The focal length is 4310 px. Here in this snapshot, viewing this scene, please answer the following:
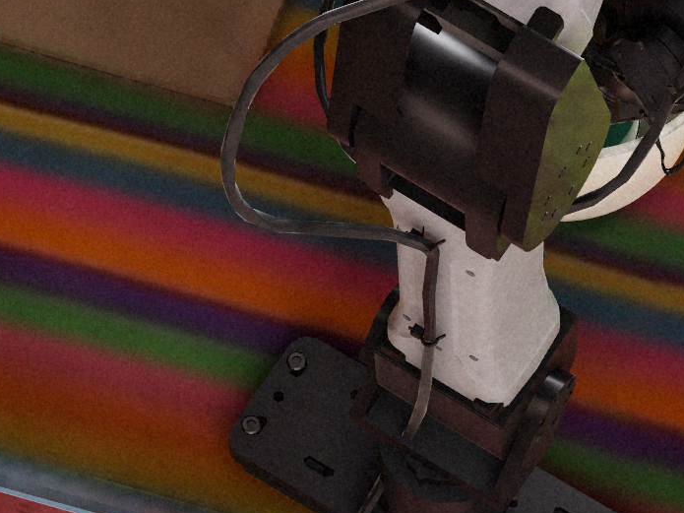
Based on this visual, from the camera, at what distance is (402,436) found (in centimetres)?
192.0

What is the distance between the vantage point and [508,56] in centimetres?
156.5

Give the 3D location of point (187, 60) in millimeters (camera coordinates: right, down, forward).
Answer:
(-76, -96, 2107)

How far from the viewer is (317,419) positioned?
6.569ft

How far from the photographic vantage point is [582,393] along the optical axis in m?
2.038

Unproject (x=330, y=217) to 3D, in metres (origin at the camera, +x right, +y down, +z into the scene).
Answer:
(-0.006, -0.019, 2.078)

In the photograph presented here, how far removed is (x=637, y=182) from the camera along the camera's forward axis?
204.1 centimetres

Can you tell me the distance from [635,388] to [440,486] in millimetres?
155

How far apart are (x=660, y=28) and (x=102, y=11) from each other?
478mm

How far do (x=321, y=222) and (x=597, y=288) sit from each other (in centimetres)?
40.8

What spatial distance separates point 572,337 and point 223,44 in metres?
0.311

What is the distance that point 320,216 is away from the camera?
207.8cm

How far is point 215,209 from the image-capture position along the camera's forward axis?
2.078 m

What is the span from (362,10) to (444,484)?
40.7 cm

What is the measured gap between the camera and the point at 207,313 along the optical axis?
205.3 cm

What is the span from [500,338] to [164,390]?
274 millimetres

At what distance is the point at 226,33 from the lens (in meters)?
2.115

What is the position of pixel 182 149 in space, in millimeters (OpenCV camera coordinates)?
(-77, -52, 2092)
